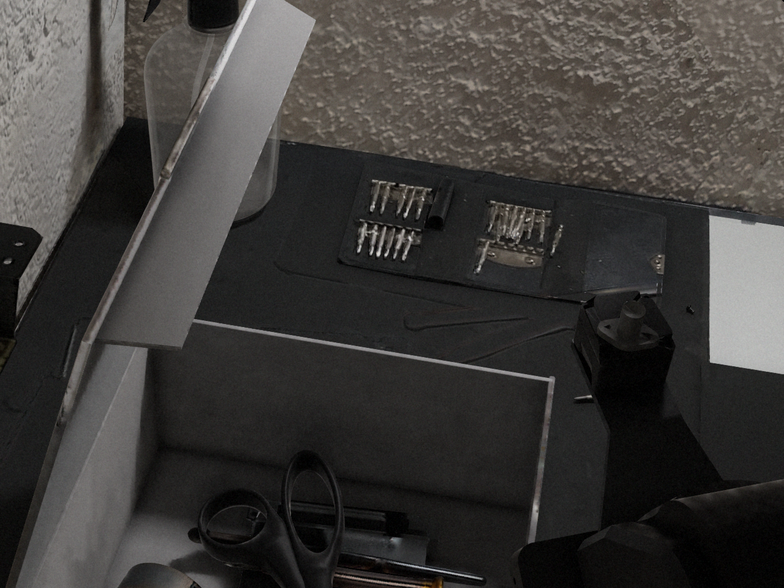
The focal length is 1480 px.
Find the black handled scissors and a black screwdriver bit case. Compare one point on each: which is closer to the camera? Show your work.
Black handled scissors: pixel (288, 558), depth ~ 69.9 cm
Black screwdriver bit case: pixel (409, 211), depth ~ 95.8 cm
Depths: 69.9 < 95.8
Answer: black handled scissors
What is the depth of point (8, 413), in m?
0.807
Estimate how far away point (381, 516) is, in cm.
75.8
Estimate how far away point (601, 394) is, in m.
0.482
